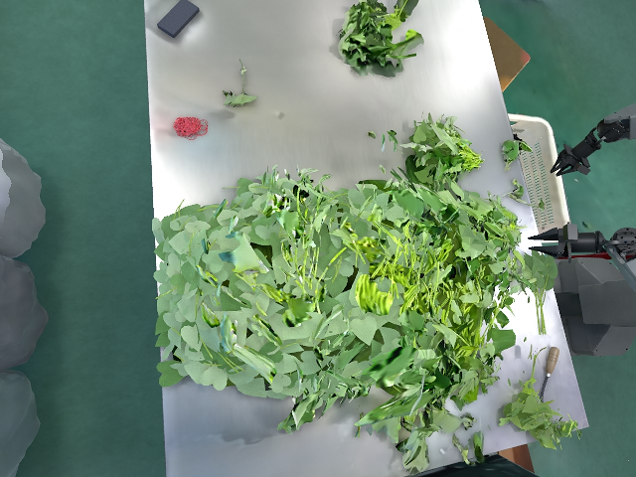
The actual distance between point x=187, y=192 and point x=383, y=97 is close to 74 cm.
Of point x=599, y=235 and point x=334, y=118, nearest the camera position is point x=599, y=235.
From the viewpoint of this photo, point x=187, y=192 is 101 cm away.
In camera coordinates, point x=524, y=56 has a depth of 164 cm.
Point x=363, y=46 and point x=334, y=118 are 29 cm apart.
Point x=363, y=46 is at a depth of 121 cm.
Point x=383, y=97 is at a depth of 123 cm.
Measured from the camera, point x=332, y=304 is 85 cm away.
